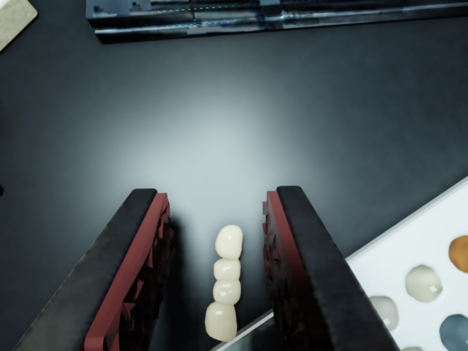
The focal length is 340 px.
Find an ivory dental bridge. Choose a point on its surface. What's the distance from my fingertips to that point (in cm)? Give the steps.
Where the fingertips would meet: pixel (218, 224), depth ~ 7.5 cm
Ivory dental bridge: pixel (217, 327), depth ~ 8.4 cm
Forward = object depth - fingertip depth = 8.4 - 7.5 = 0.9 cm
Right of the fingertips ~ -0.1 cm
Down from the fingertips ~ 2.7 cm
Distance = sqrt(forward**2 + right**2 + down**2) = sqrt(0.9**2 + (-0.1)**2 + 2.7**2) = 2.8 cm
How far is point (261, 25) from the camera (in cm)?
10.1
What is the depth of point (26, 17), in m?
0.10
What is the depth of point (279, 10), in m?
0.10
